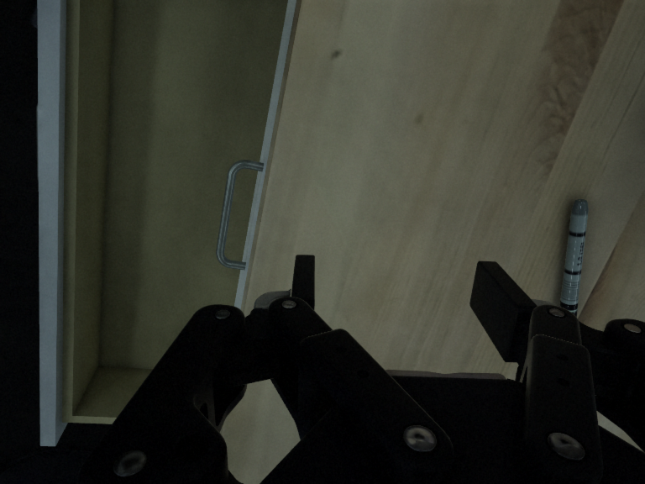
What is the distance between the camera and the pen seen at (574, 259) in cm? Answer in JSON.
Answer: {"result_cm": 30.8}
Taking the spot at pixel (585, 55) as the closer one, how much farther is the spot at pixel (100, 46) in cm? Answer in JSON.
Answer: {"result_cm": 17.6}
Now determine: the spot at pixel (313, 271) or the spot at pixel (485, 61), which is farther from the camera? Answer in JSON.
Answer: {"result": "spot at pixel (485, 61)"}
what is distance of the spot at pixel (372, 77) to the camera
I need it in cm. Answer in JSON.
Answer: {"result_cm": 24.4}
